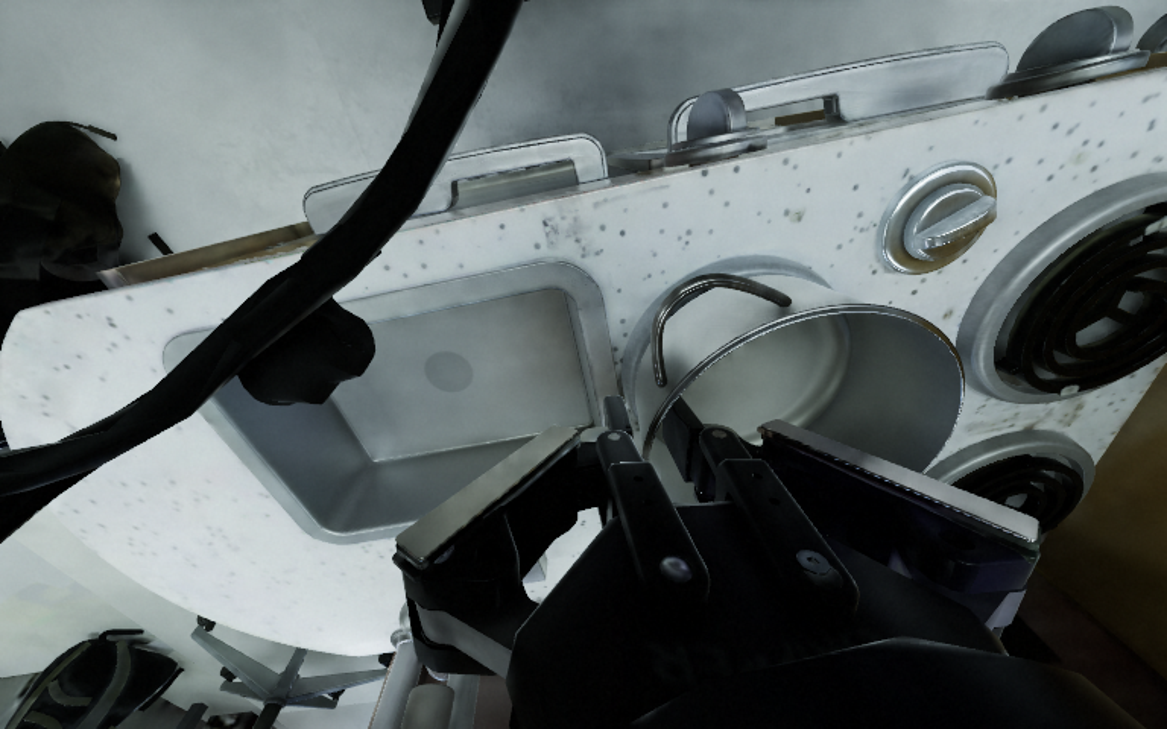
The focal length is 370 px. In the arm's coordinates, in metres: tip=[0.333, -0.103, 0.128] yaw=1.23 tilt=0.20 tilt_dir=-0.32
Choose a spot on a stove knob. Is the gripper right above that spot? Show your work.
Stove knob: pixel (955, 230)
Spot straight below the gripper: (624, 351)
Gap right in the image ≈ 0.148 m
Gap up in the image ≈ 0.071 m
Image right, in the arm's axes = (cos(yaw), sin(yaw)) = (cos(1.23), sin(1.23)) = (0.334, 0.942)
Image up, in the arm's axes = (-sin(yaw), cos(yaw)) = (-0.942, 0.334)
Move = gap right × image right + gap up × image up = 0.148 × (0.334, 0.942) + 0.071 × (-0.942, 0.334) = (-0.017, 0.163) m
Target = tip + move = (0.333, -0.103) + (-0.017, 0.163) = (0.316, 0.060) m
Length of the move = √((-0.017)² + 0.163²) = 0.164 m
Lined up (within 0.02 m)? 0.164 ≥ 0.02, so no
